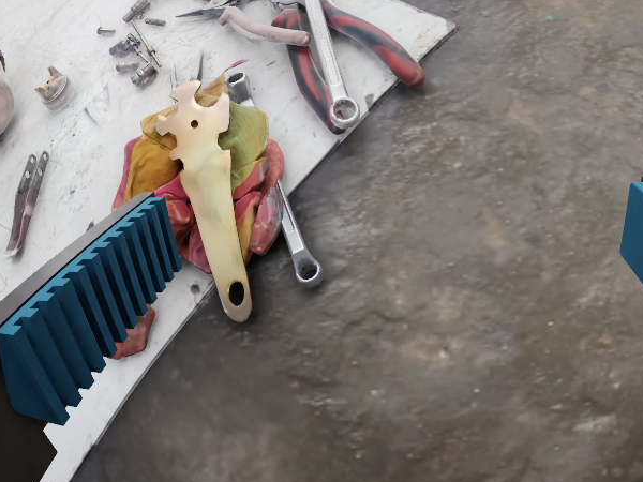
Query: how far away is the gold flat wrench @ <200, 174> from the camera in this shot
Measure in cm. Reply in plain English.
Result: About 29.4 centimetres.
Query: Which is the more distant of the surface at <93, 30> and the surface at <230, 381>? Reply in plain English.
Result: The surface at <93, 30>, it's more distant.
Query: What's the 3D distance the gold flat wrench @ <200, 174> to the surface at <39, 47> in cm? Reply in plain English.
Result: Around 39.5 centimetres.
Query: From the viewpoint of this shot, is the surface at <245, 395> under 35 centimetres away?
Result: Yep.
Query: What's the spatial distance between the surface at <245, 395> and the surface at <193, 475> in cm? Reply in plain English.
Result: Straight line: 6.4 centimetres.
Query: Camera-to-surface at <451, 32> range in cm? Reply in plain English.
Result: 33.6 centimetres or so.
